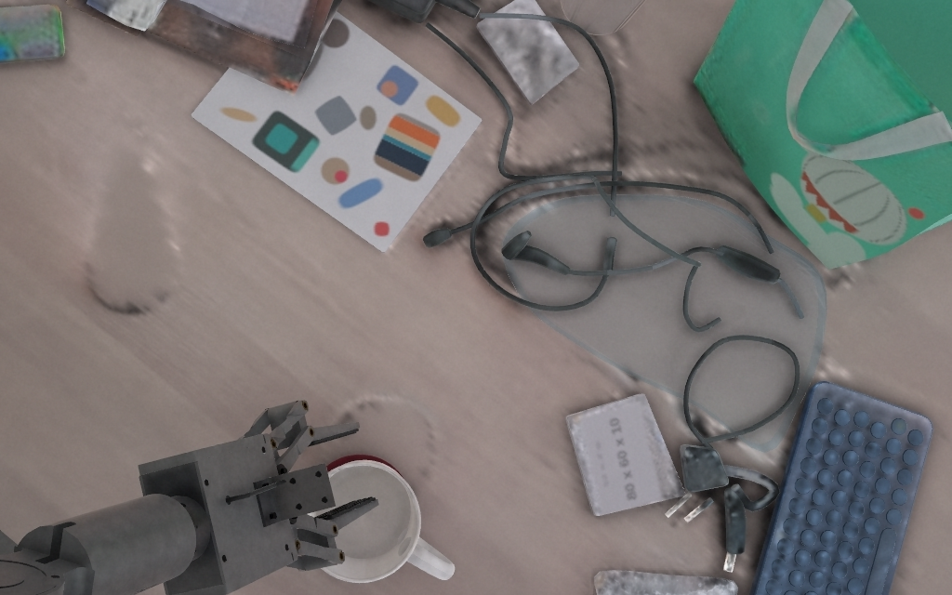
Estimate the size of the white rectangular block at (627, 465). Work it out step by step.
True span ~ 9.0 cm
Edge pixels: (610, 402), (639, 506)
Span in pixels = sqrt((639 - 610)**2 + (506 - 402)**2) = 108 px
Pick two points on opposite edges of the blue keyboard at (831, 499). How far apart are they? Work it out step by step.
True span ~ 11.8 cm
Edge pixels: (781, 485), (908, 522)
Span in pixels = sqrt((908 - 781)**2 + (522 - 485)**2) = 132 px
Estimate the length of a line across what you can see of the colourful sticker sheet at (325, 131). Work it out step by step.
True span ~ 14.8 cm
Edge pixels: (287, 184), (387, 49)
Span in pixels = sqrt((387 - 287)**2 + (184 - 49)**2) = 168 px
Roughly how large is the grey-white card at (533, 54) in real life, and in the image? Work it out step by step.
True span ~ 7.3 cm
Edge pixels: (509, 18), (555, 86)
Span in pixels = sqrt((555 - 509)**2 + (86 - 18)**2) = 82 px
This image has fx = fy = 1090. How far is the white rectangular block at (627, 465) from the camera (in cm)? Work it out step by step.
Depth = focal length * true span / span in pixels = 1090 * 9.0 / 108 = 90.8 cm
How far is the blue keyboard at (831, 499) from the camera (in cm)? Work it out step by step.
Depth = focal length * true span / span in pixels = 1090 * 11.8 / 132 = 97.4 cm
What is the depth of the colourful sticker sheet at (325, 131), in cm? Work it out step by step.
Depth = focal length * true span / span in pixels = 1090 * 14.8 / 168 = 96.0 cm
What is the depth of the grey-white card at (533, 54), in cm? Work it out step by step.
Depth = focal length * true span / span in pixels = 1090 * 7.3 / 82 = 97.0 cm
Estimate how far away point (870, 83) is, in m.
0.755
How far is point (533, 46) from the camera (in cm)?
95.7
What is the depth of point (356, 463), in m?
0.801
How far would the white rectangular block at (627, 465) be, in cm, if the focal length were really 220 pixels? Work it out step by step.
Depth = focal length * true span / span in pixels = 220 * 9.0 / 108 = 18.3 cm
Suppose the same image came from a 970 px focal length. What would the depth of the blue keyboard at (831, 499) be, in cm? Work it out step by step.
Depth = focal length * true span / span in pixels = 970 * 11.8 / 132 = 86.7 cm
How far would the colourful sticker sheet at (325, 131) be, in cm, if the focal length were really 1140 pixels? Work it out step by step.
Depth = focal length * true span / span in pixels = 1140 * 14.8 / 168 = 100.4 cm
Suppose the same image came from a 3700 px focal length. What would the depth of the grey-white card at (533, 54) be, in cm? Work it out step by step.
Depth = focal length * true span / span in pixels = 3700 * 7.3 / 82 = 329.4 cm
